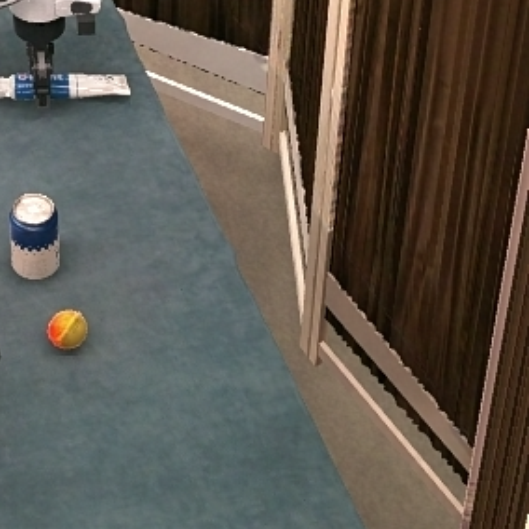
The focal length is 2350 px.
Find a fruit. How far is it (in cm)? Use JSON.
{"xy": [71, 328], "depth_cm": 310.1}
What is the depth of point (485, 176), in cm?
327.1
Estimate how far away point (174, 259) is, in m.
3.24
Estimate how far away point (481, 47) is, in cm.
316.1
